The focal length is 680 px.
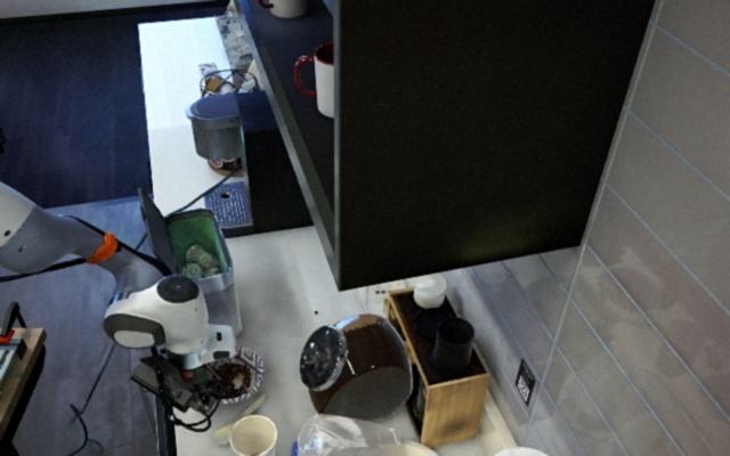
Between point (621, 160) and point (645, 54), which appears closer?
point (645, 54)

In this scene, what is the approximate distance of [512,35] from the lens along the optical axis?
2.254ft

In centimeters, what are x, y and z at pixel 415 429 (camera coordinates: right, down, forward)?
(10.4, 41.2, 138.7)

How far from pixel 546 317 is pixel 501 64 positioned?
0.494 m

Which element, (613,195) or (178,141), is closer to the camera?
(613,195)

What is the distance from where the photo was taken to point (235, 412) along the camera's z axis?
142.1 centimetres

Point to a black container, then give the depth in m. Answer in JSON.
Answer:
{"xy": [445, 355], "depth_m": 1.242}

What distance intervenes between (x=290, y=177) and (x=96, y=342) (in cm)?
136.4

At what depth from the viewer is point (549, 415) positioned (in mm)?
1109

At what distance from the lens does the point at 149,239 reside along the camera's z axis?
134.9 cm

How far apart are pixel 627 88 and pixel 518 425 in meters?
0.698

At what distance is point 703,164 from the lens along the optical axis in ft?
2.239

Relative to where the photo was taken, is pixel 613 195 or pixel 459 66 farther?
pixel 613 195

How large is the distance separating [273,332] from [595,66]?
1.057m

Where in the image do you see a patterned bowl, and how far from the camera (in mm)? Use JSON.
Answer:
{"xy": [258, 371], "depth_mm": 1470}

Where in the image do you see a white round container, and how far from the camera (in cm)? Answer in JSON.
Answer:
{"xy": [432, 293], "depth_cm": 136.7}

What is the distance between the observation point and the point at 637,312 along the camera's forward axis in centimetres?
83.1

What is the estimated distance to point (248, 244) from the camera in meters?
1.824

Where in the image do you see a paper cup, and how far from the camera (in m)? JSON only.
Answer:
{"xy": [245, 433], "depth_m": 1.298}

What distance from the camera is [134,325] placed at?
1171mm

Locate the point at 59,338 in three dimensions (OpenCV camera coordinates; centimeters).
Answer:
(-120.0, 43.3, 266.4)
